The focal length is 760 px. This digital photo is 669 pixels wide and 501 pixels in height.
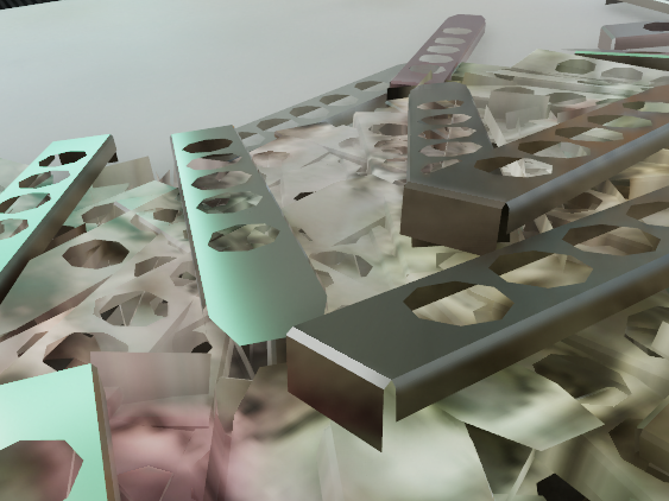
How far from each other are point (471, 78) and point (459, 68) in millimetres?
22

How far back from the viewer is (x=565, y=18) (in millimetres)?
358

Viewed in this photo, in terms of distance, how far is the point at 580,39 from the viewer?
0.327 meters

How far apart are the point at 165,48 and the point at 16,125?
0.319ft

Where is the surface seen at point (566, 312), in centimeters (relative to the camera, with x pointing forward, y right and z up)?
(8.9, 2.6, -0.7)

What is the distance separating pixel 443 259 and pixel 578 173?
0.080 ft

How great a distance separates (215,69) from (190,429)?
22.6cm

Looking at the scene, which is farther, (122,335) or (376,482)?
(122,335)

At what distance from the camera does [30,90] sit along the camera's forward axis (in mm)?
281

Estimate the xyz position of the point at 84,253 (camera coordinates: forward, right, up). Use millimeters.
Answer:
(154, -52, -1)

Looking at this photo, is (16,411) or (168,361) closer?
(16,411)

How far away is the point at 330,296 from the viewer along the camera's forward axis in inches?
4.63

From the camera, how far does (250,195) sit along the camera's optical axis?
171mm

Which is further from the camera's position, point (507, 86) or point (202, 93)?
point (202, 93)

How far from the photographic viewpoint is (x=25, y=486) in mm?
82

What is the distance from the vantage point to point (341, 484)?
7.3 cm

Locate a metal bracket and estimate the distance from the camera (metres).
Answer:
[330, 378], 0.079 metres

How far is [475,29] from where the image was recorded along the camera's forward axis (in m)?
0.321
